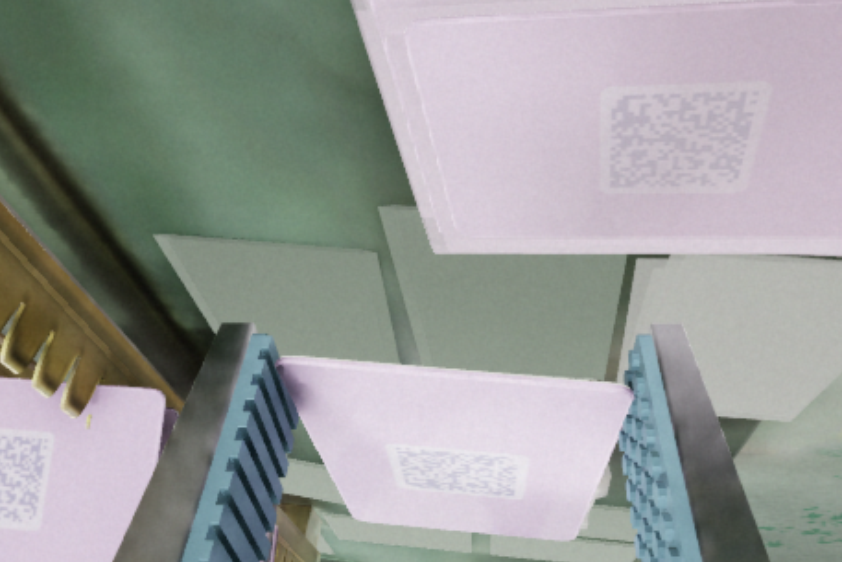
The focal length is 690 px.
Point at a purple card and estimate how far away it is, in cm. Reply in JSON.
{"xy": [406, 454], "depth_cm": 12.8}
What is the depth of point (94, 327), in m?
0.192
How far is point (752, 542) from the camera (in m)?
0.079
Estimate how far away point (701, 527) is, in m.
0.080
